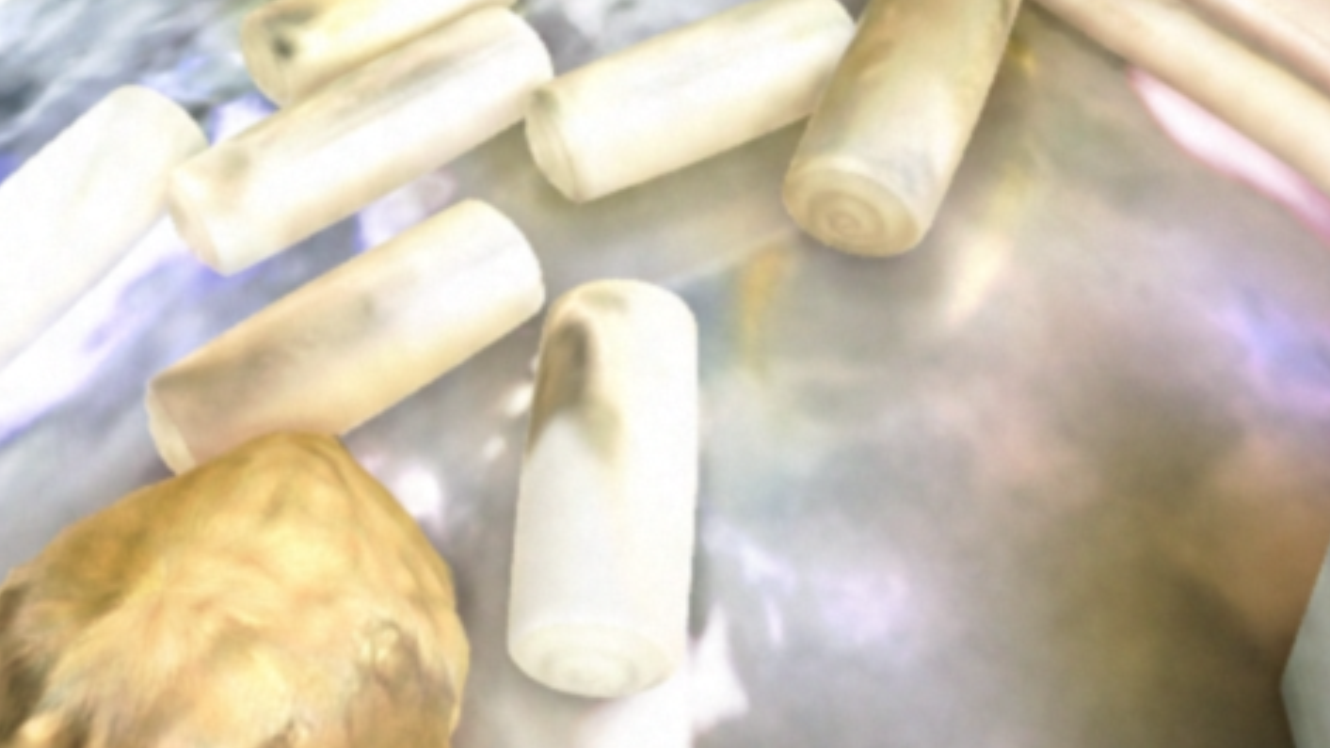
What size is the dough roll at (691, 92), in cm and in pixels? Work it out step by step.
Actual size ≈ 16.6 cm
Endpoints: (534, 153), (854, 30)
Apparent size = √((854 − 534)² + (153 − 30)²) = 343 px
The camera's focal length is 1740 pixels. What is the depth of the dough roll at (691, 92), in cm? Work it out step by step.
Distance from the camera = focal length × actual size / apparent size = 1740 × 16.6 / 343 = 84.2 cm
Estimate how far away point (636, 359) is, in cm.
70.5
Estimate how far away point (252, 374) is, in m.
0.730
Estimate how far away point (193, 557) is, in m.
0.623
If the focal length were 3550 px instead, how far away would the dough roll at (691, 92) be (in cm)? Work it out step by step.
Distance from the camera = focal length × actual size / apparent size = 3550 × 16.6 / 343 = 171.8 cm
